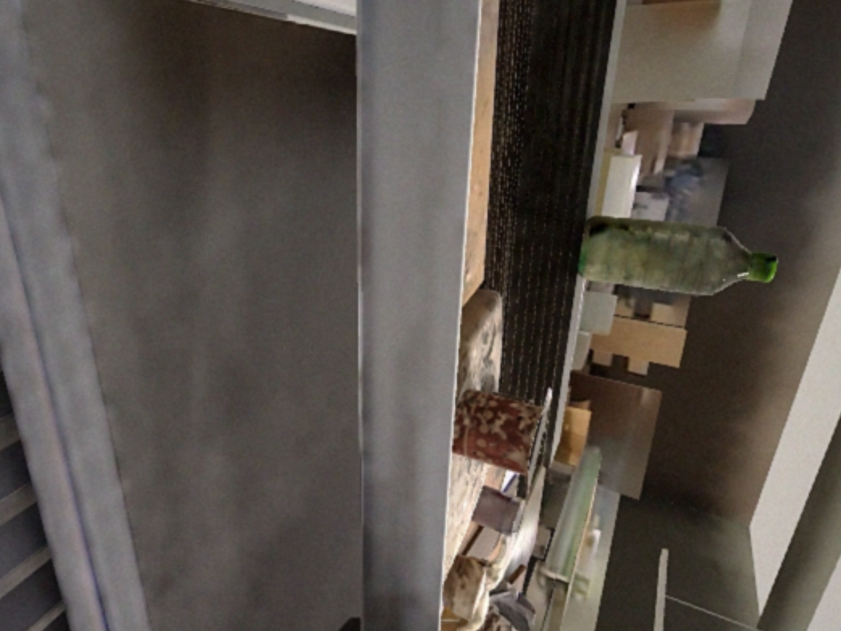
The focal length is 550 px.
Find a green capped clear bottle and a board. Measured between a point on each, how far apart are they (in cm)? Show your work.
Green capped clear bottle: at (699, 259), depth ≈ 60.1 cm
Board: at (402, 388), depth ≈ 8.0 cm
Offset across the image ≈ 36.5 cm
Depth offset = 60.1 − 8.0 = 52.1 cm
Straight-line distance = √(offset across the image² + depth offset²) = √(36.5² + 52.1²) = 63.6 cm
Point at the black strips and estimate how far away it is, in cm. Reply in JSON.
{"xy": [572, 41], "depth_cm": 58.8}
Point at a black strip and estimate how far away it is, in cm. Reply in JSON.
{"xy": [556, 412], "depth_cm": 79.4}
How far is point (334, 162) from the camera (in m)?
0.162
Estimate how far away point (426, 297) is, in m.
0.074
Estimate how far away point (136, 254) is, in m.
0.098
